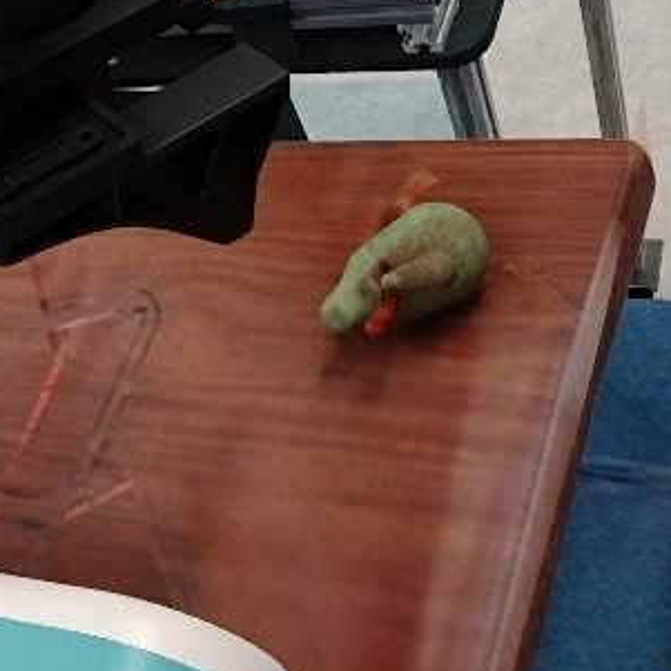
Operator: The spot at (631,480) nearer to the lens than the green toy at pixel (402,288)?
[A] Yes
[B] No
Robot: [B] No
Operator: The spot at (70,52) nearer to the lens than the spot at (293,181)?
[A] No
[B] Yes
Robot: [B] Yes
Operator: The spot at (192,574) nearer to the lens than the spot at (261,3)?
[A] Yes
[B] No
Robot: [A] Yes
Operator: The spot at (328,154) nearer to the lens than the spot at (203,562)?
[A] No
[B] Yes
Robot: [A] No
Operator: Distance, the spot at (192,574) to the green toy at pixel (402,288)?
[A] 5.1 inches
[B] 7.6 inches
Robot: [A] 5.1 inches
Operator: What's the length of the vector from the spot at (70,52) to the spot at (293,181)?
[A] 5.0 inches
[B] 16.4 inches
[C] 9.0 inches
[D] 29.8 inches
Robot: [C] 9.0 inches
